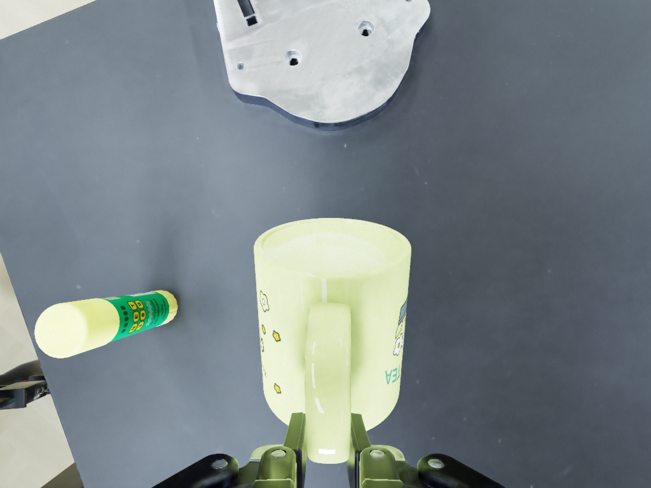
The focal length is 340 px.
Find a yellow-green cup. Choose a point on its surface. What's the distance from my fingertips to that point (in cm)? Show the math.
Where the fingertips would meet: pixel (326, 435), depth ≈ 15.9 cm
Yellow-green cup: pixel (340, 351), depth ≈ 12.9 cm
Forward = object depth − fingertip depth = 12.9 − 15.9 = -3.0 cm
Right of the fingertips ≈ 0.5 cm
Down from the fingertips ≈ -4.9 cm
Distance = √(forward² + right² + down²) = √((-3.0)² + 0.5² + (-4.9)²) = 5.8 cm
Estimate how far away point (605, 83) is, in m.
0.311
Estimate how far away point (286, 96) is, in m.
0.295
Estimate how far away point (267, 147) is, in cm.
31.1
